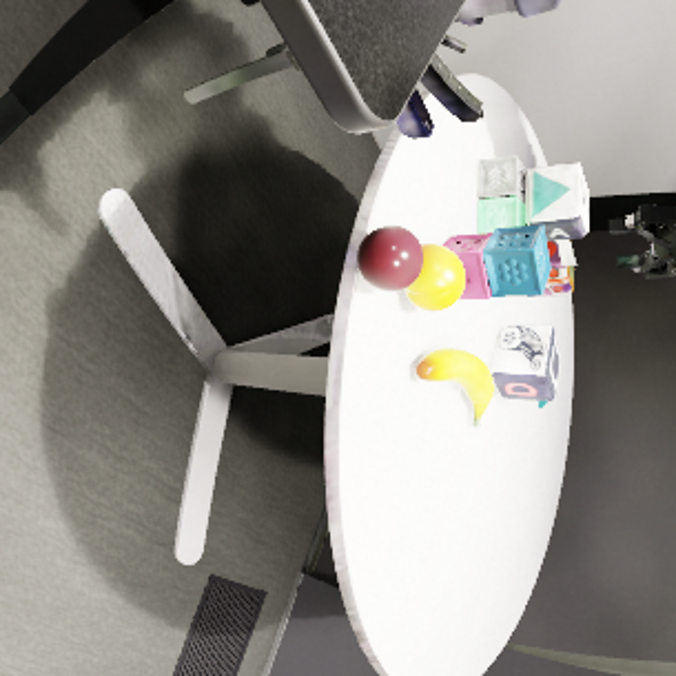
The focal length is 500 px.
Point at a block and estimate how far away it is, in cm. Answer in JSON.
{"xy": [517, 362], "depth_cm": 64.2}
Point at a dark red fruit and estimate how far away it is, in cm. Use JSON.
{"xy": [395, 269], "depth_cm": 36.6}
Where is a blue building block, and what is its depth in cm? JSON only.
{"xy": [515, 247], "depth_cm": 47.9}
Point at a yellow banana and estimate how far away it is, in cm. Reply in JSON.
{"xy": [459, 364], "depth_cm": 49.0}
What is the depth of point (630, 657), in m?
0.901
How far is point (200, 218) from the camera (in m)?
1.099
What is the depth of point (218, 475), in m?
1.131
